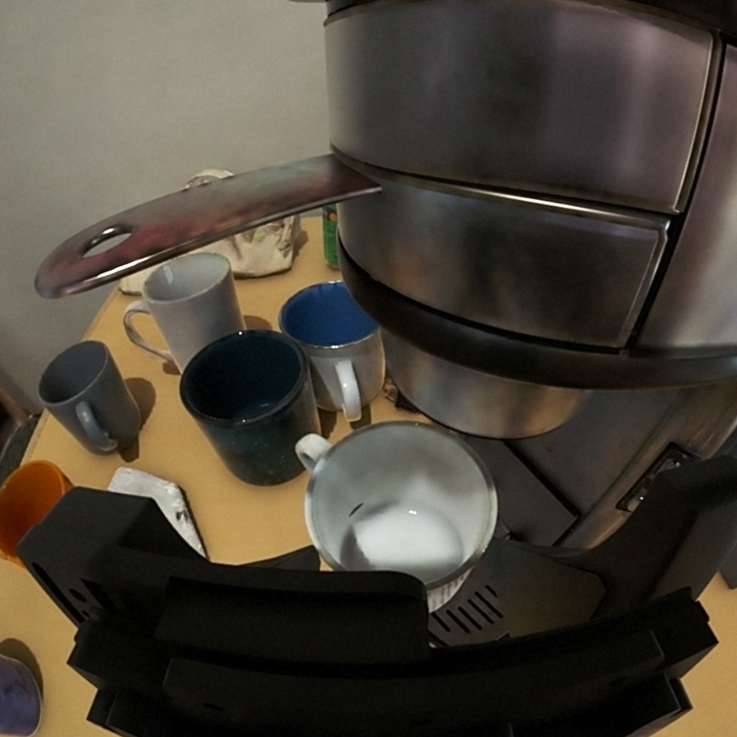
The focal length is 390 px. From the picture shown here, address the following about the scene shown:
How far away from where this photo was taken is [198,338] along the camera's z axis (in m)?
0.338

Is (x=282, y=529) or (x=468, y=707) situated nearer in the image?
(x=468, y=707)

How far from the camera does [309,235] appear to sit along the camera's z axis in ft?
2.134

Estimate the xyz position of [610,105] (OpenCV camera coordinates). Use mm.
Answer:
(26, -29, 30)

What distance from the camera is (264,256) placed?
0.552m

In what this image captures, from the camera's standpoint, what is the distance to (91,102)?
47.5cm

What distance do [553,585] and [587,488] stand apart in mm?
113

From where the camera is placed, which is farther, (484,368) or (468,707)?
(484,368)

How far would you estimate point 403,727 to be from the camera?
27 mm

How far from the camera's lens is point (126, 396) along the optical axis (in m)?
0.342

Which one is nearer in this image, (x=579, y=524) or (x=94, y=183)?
(x=579, y=524)

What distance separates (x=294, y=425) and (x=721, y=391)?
0.846ft

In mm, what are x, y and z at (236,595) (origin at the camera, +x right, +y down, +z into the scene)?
(-15, 26, 38)

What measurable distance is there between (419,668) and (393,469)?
0.172m

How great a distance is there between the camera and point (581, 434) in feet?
0.546

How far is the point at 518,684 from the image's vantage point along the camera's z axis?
25 mm

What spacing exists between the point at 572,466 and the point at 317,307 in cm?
28.2
